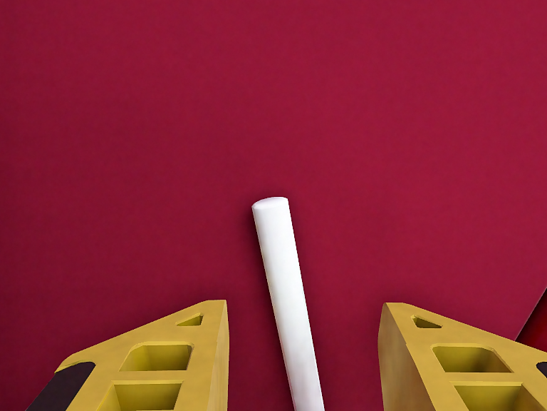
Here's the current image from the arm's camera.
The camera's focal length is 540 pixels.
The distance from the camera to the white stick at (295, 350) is 13.1 centimeters.
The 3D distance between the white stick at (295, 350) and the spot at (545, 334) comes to 6.2 centimeters.
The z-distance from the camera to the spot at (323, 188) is 11.6 centimeters.
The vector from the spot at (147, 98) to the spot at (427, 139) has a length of 5.8 centimeters.
